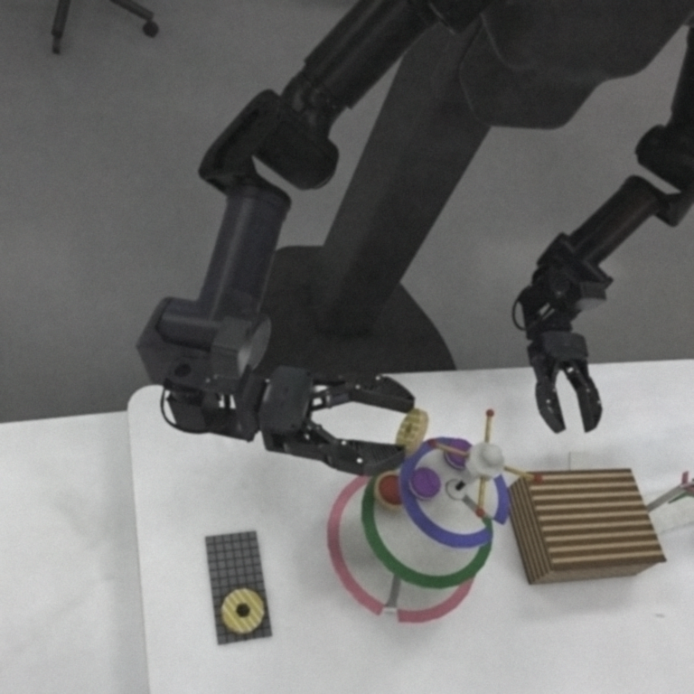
The range offset of point [105, 538] beyond the stand @ [490, 461] is 22 centimeters.
In camera coordinates, the macaron @ [426, 482] has a depth of 86 centimeters.
Weighing the striped box @ [608, 524] against point [75, 317] for camera distance, the nearer is the striped box @ [608, 524].
Given point [566, 312] and the cooling rack @ [226, 553], the farther one from the lens is point [566, 312].
The distance from the striped box @ [608, 524] to the cooling rack @ [226, 553] is 57 centimeters.
The estimated depth of point [472, 315] from the camera is 245 centimeters.
